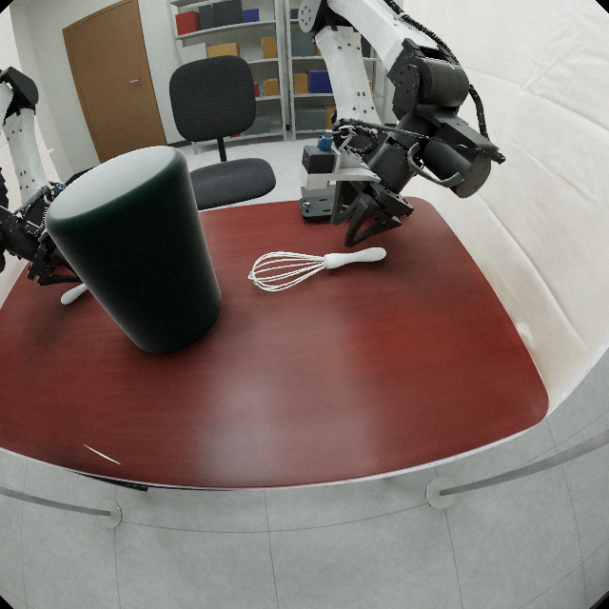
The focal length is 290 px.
Input: Distance of the dark green cylinder near column 127, row 202 from the lens? Answer in a sentence.
Output: The z-distance from the camera to the dark green cylinder near column 127, row 202 is 19.0 cm.
Input: Calculate the distance from the dark green cylinder near column 127, row 202 to the white whisk near column 329, row 260. Answer in a sentence.
Output: The distance of the dark green cylinder near column 127, row 202 from the white whisk near column 329, row 260 is about 27.5 cm.
Input: Tell me how far into the scene the white whisk near column 329, row 260 sits, measured from the camera. Answer in a sentence.
Output: The picture puts the white whisk near column 329, row 260 at a depth of 40.2 cm.
Input: How long would a straight line from the point at column 311, row 541 to the point at column 472, row 410 be? Answer in a sentence.
Output: The distance separating the point at column 311, row 541 and the point at column 472, row 410 is roughly 79.5 cm.
Input: Depth comparison between the point at column 316, row 0 and the point at column 328, row 487: which is farther? Answer in a sentence.
Output: Of the point at column 316, row 0 and the point at column 328, row 487, the camera is farther from the point at column 328, row 487.
Input: Work out how far the point at column 123, row 264 is from the camera's viewpoint. Answer in a sentence.
Output: From the viewpoint of this photo, the point at column 123, row 264 is 22.0 cm away.
Input: Is the point at column 311, row 541 less than 50 cm away from where the picture was taken? Reply YES or NO.
Output: NO
